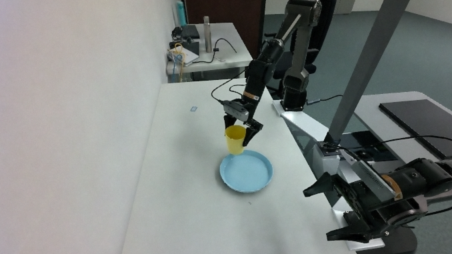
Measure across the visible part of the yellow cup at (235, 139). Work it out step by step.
Physical size ≈ 10.1 cm
Opposite edges: (235, 125), (235, 154)
Apparent size = 154 - 125 = 29 px
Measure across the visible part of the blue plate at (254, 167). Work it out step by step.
Physical size ≈ 18.4 cm
Opposite edges: (220, 171), (273, 171)
Apparent size = 273 - 220 = 53 px
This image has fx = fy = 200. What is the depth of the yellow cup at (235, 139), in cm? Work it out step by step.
Distance from the camera = focal length × physical size / apparent size = 200 × 10.1 / 29 = 69.7 cm
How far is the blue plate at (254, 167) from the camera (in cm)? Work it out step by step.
Distance from the camera = focal length × physical size / apparent size = 200 × 18.4 / 53 = 69.4 cm
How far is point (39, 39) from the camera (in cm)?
31.9
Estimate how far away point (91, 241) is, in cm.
39.4
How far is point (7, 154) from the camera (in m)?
0.252
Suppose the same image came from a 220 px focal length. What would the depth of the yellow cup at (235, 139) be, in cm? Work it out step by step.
Distance from the camera = focal length × physical size / apparent size = 220 × 10.1 / 29 = 76.6 cm
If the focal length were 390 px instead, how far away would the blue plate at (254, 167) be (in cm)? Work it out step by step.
Distance from the camera = focal length × physical size / apparent size = 390 × 18.4 / 53 = 135.4 cm
